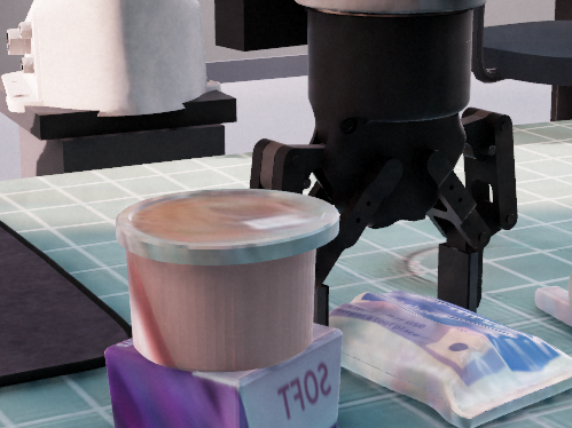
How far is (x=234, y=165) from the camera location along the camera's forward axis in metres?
1.074

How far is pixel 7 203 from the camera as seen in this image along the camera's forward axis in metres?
0.971

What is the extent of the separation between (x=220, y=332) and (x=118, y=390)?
0.060m

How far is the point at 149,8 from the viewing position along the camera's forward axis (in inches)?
46.77

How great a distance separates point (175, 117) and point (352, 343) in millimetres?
579

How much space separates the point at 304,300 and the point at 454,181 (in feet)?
0.505

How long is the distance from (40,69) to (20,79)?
0.390 ft

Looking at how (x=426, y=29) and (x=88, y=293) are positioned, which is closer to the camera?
(x=426, y=29)

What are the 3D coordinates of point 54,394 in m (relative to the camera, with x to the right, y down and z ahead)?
(-0.102, 0.080, 0.646)

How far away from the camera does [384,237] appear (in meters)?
0.886

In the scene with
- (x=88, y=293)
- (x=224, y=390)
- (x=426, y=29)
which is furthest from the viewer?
(x=88, y=293)

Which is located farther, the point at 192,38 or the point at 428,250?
the point at 192,38

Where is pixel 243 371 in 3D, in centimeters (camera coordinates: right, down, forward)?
(-1.6, 5.9, 54.7)

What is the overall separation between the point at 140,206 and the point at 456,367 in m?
0.152

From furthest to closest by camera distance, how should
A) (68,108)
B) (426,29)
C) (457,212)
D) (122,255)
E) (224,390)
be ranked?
(68,108) > (122,255) > (457,212) > (426,29) > (224,390)

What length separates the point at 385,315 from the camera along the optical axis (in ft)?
2.199

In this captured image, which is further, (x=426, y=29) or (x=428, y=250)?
(x=428, y=250)

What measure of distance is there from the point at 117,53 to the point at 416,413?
63.2 cm

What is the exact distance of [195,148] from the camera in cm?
121.8

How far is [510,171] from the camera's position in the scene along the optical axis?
712mm

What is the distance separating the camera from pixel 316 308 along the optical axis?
2.165 ft

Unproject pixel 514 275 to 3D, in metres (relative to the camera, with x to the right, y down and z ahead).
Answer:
(0.127, 0.034, 0.810)

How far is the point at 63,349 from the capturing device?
2.253 feet
